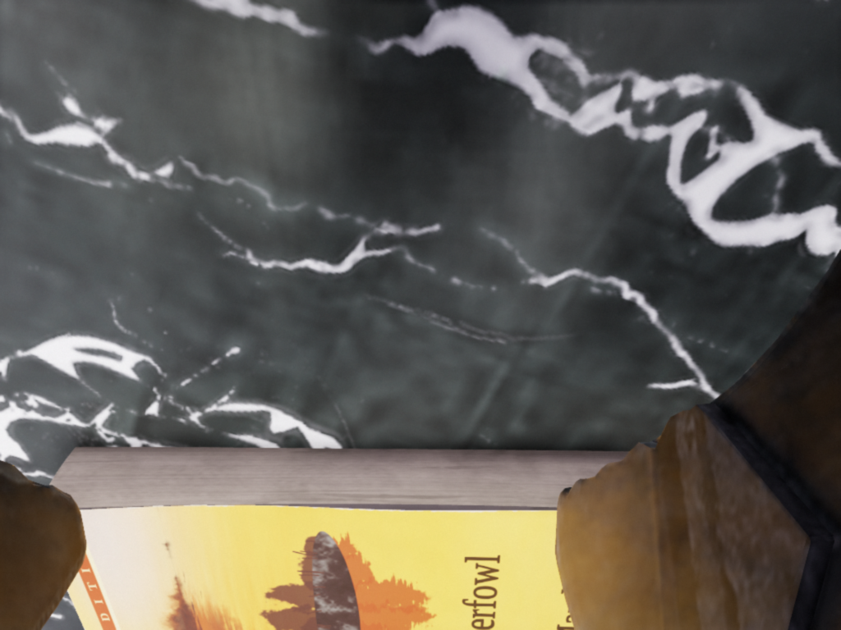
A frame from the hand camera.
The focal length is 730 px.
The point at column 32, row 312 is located 3.6in from the end effector's fingertips.
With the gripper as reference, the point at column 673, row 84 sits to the right.
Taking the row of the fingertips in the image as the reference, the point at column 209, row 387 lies above it.
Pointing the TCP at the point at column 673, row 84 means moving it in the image up.
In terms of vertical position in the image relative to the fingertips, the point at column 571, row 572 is further down.
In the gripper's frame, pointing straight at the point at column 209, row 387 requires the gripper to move down.
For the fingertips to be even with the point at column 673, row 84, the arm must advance 1.7in.
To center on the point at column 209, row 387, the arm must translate left.
